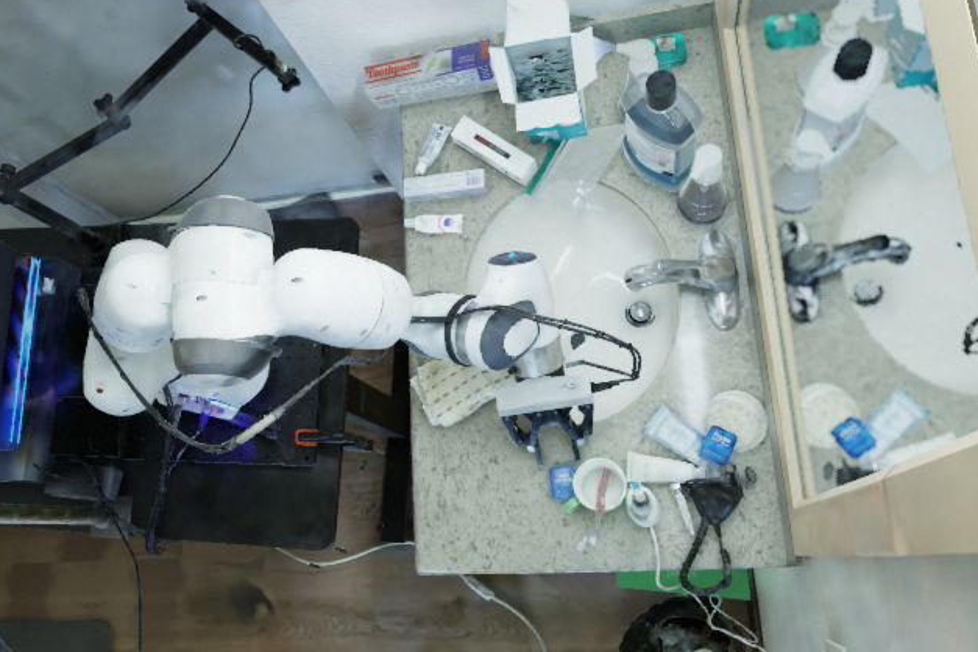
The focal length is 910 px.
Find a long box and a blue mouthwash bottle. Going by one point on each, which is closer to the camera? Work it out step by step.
Long box: pixel (465, 186), depth: about 155.6 cm
Blue mouthwash bottle: pixel (651, 130), depth: about 131.2 cm
Compare the depths: 131.2 < 155.6
Closer: blue mouthwash bottle
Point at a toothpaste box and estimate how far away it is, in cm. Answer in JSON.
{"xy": [421, 83], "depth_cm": 156.7}
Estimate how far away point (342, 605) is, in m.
2.33
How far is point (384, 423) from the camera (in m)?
2.11
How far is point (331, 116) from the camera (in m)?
2.17
